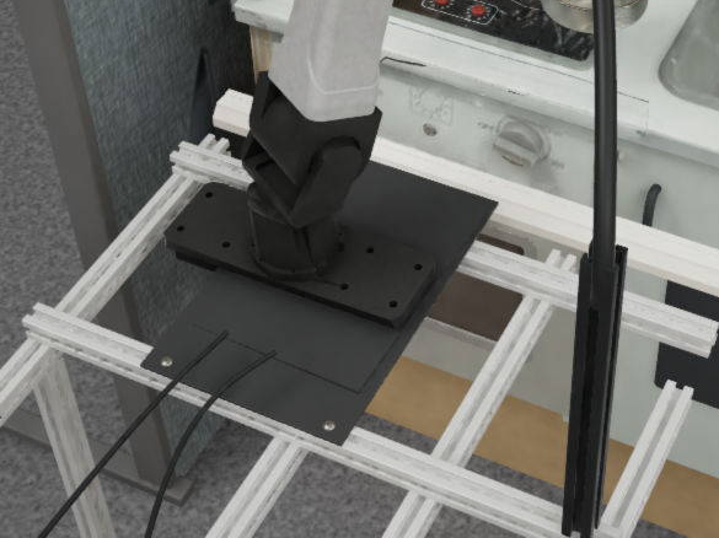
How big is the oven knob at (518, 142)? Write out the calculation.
Physical span: about 4.1 cm
Opposite edges: (500, 130), (539, 156)
Span in the image = sqrt((539 - 500)^2 + (156 - 130)^2) = 47 px
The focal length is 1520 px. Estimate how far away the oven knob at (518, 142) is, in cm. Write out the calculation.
Depth = focal length * physical span / span in the image = 1520 * 4.1 / 47 = 132.6 cm
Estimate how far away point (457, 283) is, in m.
1.515
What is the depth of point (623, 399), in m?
1.522
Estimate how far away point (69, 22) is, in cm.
129.1
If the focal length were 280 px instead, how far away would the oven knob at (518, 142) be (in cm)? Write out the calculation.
Depth = focal length * physical span / span in the image = 280 * 4.1 / 47 = 24.4 cm
